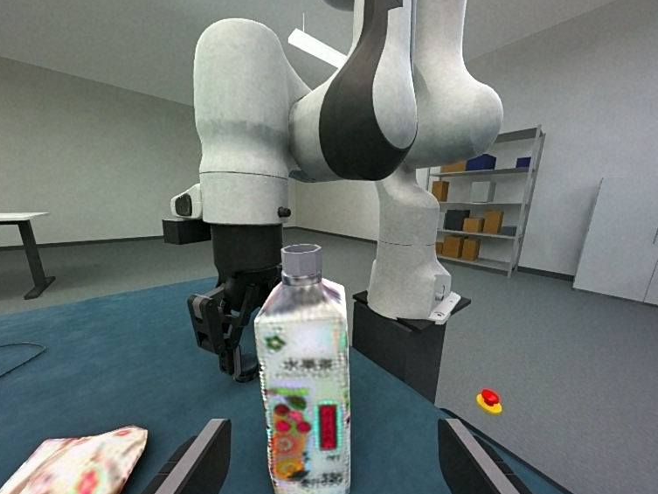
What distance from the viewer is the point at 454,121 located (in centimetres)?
30.4

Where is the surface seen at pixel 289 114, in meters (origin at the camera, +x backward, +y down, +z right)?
(-0.233, -0.142, -0.042)

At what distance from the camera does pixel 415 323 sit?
382 mm

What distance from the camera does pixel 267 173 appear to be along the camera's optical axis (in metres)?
0.204

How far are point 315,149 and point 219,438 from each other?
21.2cm

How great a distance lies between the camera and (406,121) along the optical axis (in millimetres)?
181

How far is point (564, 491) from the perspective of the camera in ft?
1.952

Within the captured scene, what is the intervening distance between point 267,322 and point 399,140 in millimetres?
174

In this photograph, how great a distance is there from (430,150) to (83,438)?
51.4 centimetres

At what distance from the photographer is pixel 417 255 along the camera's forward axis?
0.390m

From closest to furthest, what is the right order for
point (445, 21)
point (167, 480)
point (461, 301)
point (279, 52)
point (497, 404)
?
point (167, 480) < point (279, 52) < point (445, 21) < point (461, 301) < point (497, 404)

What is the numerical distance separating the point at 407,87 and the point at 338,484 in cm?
31.3

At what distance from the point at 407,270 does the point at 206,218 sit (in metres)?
0.329

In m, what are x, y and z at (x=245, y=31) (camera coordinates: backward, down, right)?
(-0.179, -0.177, -0.069)

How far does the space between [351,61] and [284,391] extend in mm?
241

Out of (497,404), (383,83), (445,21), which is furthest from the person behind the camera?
(497,404)

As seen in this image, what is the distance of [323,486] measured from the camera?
6.24 inches

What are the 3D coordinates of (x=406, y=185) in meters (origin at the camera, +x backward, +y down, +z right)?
(-0.400, -0.112, 0.144)

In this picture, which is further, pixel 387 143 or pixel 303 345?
pixel 387 143

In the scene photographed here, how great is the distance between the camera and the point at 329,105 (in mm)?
175

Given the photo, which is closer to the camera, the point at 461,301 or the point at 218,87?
the point at 218,87

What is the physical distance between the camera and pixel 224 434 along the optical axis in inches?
3.25

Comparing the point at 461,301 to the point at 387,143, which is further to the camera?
the point at 461,301
